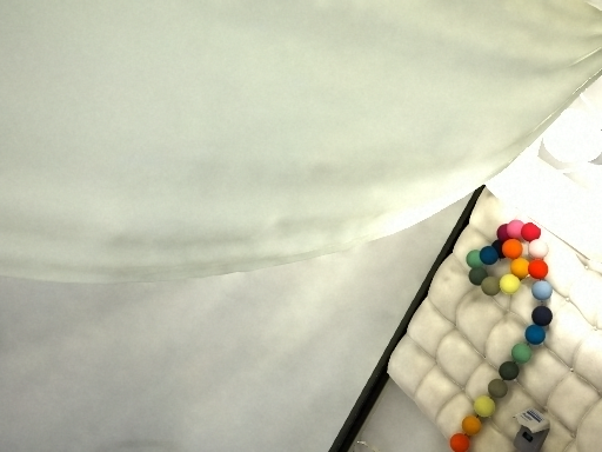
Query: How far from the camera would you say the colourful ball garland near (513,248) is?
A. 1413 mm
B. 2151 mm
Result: A
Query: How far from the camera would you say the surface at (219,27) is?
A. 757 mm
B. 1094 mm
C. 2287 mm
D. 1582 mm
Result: A
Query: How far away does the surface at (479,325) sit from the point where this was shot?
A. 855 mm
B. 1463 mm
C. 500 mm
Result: B
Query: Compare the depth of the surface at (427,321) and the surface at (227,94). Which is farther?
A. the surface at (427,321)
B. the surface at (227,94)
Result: A
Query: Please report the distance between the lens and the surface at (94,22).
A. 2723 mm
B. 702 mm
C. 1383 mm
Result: B
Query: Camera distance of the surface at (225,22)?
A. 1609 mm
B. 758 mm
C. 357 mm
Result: B
